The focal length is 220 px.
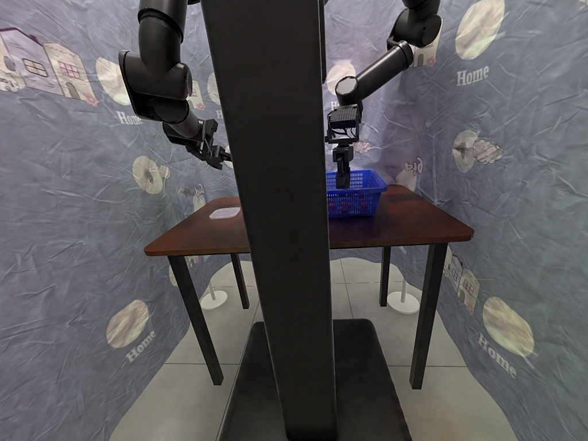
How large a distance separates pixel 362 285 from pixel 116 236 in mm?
1407

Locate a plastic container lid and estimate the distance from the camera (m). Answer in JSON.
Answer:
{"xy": [232, 213], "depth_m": 0.950}

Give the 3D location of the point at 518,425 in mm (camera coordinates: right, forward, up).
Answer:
(572, 562, -524)

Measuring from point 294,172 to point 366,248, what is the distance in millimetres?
1123

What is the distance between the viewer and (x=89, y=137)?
24.36 inches

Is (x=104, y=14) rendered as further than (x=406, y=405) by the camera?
No

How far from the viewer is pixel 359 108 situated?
0.768 metres

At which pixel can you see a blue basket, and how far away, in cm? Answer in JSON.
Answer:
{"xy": [373, 182], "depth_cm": 87.0}

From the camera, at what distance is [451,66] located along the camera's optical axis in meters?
0.674

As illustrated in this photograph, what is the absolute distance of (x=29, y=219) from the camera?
494mm

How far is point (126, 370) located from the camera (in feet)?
2.336

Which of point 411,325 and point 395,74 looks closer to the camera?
point 395,74

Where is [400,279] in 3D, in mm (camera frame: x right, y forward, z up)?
(755, 1561, -421)

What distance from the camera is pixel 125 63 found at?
452mm

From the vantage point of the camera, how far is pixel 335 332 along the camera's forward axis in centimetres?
95.7

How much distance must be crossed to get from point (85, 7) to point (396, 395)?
1.509m

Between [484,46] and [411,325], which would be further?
[411,325]

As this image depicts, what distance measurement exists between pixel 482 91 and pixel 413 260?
2.398 ft

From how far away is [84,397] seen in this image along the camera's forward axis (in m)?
0.591
